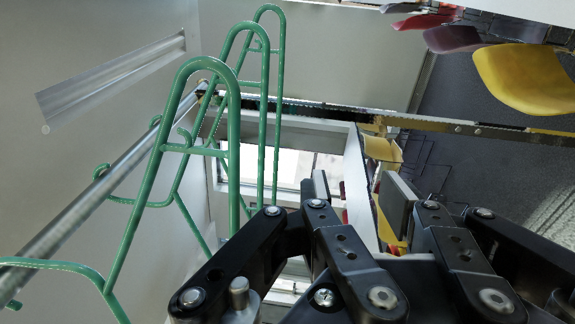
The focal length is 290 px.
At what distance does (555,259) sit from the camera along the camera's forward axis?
91 millimetres

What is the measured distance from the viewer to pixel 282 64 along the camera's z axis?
44.1 cm

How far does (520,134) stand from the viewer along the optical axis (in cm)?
60.3

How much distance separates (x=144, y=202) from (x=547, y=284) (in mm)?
236

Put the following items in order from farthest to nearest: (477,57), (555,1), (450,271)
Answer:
(477,57)
(555,1)
(450,271)

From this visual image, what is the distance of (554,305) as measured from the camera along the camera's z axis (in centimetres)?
8.4

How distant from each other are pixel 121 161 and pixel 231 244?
37.9cm

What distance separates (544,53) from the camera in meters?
1.029

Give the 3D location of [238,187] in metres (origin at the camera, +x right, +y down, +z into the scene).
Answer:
(-0.036, 0.018, 0.211)

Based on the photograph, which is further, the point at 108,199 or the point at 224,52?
the point at 108,199

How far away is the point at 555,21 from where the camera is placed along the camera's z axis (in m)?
0.750

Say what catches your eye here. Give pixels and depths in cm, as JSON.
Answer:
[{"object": "green hanger", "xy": [145, 189], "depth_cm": 22.1}, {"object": "yellow chair", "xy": [544, 80], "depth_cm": 96.3}, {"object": "clothes rack", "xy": [315, 111], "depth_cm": 62.3}]

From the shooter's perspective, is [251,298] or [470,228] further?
[470,228]

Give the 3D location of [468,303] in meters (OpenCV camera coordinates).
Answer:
(0.041, 0.032, 0.067)

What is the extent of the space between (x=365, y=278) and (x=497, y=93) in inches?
44.13

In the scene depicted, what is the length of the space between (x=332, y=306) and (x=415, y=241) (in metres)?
0.057

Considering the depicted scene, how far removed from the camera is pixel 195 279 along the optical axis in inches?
3.24

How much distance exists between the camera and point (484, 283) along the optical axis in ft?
0.234
